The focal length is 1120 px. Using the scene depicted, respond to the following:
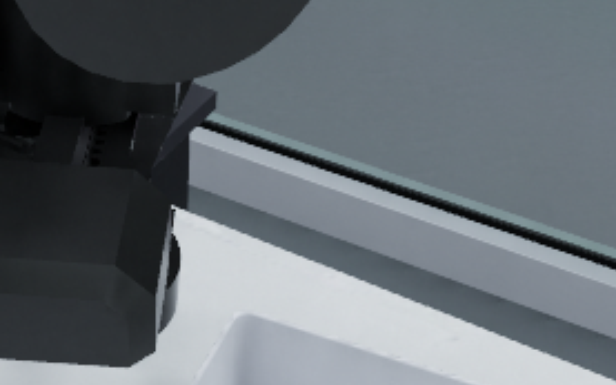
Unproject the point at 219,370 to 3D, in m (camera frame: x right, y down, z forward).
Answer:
(-0.032, 0.064, 0.403)

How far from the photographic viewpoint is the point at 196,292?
1.614 ft

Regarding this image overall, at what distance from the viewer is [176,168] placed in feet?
2.000

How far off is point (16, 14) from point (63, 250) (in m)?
0.066

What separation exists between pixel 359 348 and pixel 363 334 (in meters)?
0.081

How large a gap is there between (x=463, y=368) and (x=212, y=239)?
5.15 inches

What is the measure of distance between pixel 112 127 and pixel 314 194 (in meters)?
1.334

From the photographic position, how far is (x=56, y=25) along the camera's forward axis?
7.45 inches

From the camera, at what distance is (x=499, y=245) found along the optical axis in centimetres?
154.7

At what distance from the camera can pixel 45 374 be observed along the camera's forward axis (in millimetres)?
448

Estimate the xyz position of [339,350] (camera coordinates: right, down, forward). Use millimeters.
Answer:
(11, 57, 404)

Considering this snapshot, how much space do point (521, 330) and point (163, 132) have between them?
1245 millimetres

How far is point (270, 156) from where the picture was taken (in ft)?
5.450

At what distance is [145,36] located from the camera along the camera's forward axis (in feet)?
0.645

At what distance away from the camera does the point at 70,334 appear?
0.253m

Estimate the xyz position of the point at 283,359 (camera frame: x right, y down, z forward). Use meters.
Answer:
(-0.009, 0.062, 0.416)

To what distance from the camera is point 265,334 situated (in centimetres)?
41.2
